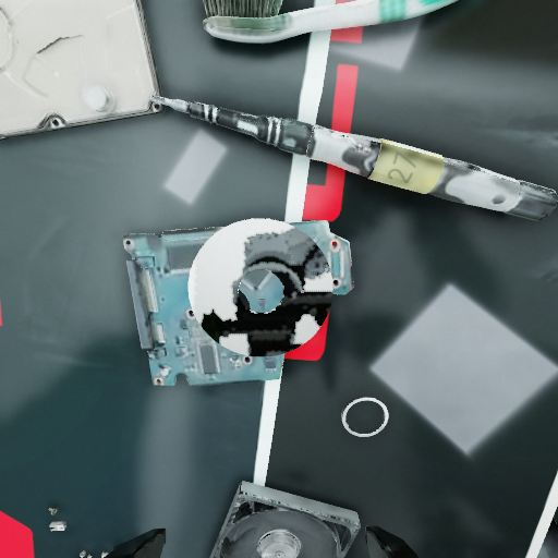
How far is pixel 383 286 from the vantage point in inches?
5.75

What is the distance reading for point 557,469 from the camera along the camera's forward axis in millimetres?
174

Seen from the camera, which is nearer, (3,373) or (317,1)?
(317,1)

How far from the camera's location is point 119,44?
0.391ft

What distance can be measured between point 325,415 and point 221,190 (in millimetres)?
122

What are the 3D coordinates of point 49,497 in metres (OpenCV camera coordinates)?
(-0.127, 0.121, 0.175)

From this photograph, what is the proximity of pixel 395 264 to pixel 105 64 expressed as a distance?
0.468ft

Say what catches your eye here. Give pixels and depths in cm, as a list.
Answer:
- silver disc [231, 245]: 13.6 cm
- blue drive circuit board [165, 328]: 14.7 cm
- thin white ring [381, 425]: 16.2 cm

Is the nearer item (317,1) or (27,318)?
(317,1)

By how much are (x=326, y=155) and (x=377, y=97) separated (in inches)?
1.33

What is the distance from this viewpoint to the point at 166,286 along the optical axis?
0.466 feet

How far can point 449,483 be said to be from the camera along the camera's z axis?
0.176 meters

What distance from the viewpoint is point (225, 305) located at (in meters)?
0.143

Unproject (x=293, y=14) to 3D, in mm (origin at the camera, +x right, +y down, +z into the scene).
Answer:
(5, -91, 109)

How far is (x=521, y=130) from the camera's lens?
13.0cm

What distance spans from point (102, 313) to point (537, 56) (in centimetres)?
21.1

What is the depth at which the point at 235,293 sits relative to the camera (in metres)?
0.142
